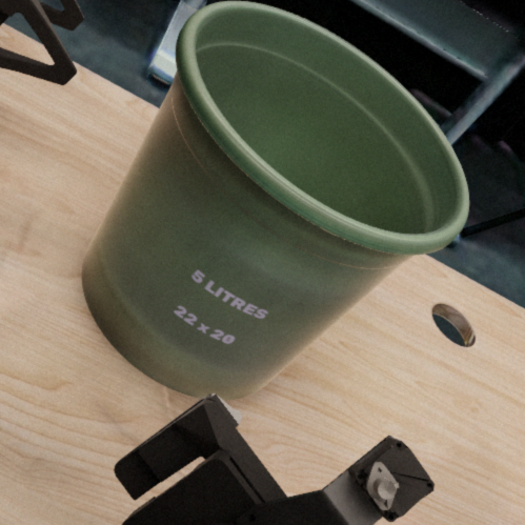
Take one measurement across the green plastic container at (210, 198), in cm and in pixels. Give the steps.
True size ≈ 17.9 cm
Opposite edges: (133, 159), (394, 270)
Size in pixels = sqrt((394 - 133)^2 + (270 - 159)^2) = 284 px
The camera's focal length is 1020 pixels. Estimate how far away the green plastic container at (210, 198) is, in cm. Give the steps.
Distance = focal length * true size / size in pixels = 1020 * 17.9 / 284 = 64.3 cm
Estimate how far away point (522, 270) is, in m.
2.52
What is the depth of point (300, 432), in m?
0.73
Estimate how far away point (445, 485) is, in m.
0.78
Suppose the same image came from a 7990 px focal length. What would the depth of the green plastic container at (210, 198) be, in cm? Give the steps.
Distance = focal length * true size / size in pixels = 7990 * 17.9 / 284 = 503.6 cm
